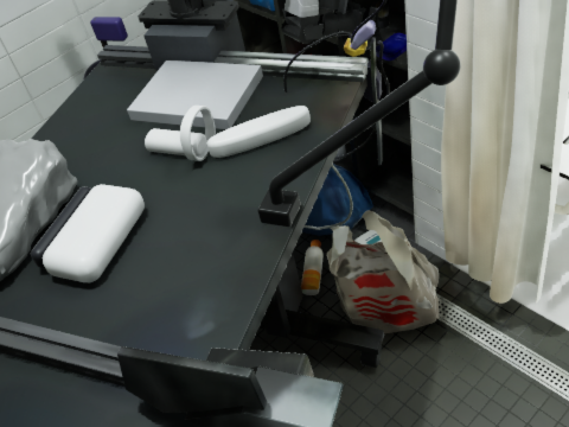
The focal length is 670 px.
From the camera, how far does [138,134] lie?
4.050 ft

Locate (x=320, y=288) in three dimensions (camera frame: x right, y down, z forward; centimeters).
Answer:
(11.1, 23.1, 206.3)

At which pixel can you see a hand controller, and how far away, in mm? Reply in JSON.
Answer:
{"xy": [199, 148], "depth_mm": 1145}

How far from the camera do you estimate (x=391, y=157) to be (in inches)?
90.58

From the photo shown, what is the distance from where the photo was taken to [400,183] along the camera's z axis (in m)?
2.21

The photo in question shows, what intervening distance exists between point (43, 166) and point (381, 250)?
1093 millimetres

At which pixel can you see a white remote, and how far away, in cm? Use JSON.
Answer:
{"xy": [235, 140], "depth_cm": 112.1}

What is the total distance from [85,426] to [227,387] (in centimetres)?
22.6

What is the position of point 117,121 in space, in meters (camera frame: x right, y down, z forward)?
(-0.318, -0.175, 1.275)

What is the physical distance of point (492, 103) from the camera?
1.47m

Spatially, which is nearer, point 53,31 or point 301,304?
point 53,31

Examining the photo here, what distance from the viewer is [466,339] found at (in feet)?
6.09

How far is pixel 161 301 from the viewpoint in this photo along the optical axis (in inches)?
37.08

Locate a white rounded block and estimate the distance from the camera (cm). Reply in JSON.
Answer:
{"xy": [88, 236], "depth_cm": 98.6}

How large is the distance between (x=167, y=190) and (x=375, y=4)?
105.7cm

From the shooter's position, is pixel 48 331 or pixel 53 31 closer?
pixel 48 331

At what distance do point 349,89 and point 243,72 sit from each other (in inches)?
8.08

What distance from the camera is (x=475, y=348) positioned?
6.018 feet

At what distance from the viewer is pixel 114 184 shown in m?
1.14

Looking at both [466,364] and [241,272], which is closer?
[241,272]
